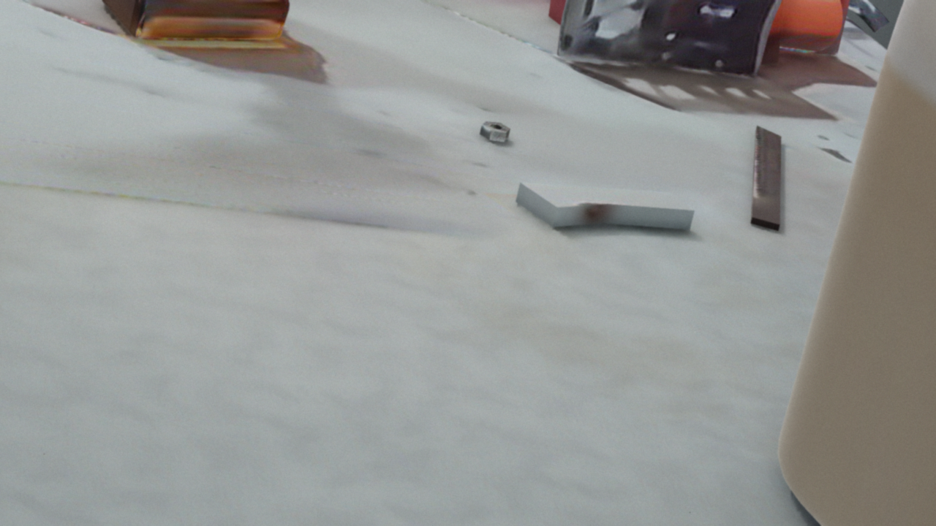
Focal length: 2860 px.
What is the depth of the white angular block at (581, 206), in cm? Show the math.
True size ≈ 10.2 cm
Edges: (518, 203), (693, 214)
Apparent size = √((693 - 518)² + (214 - 203)²) = 175 px
Depth = focal length × true size / apparent size = 2860 × 10.2 / 175 = 166.7 cm
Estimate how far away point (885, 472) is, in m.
1.25
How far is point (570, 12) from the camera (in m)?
1.88
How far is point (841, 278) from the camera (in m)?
1.30
